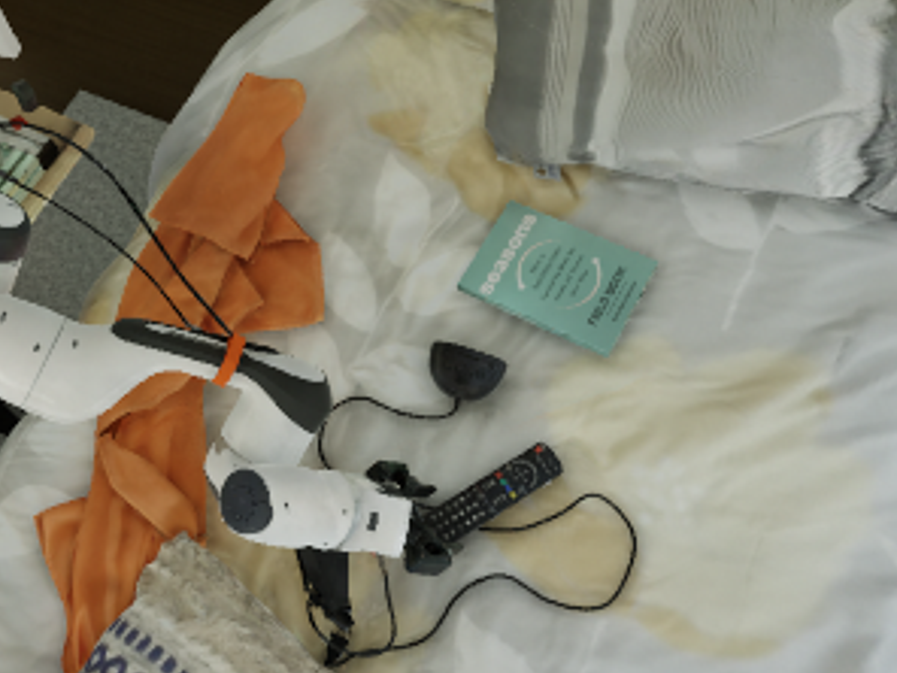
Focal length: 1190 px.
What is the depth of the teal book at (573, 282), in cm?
166.5
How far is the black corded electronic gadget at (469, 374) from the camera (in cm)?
155.5
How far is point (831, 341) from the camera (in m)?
1.569
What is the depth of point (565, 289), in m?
1.642
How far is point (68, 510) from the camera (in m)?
1.551
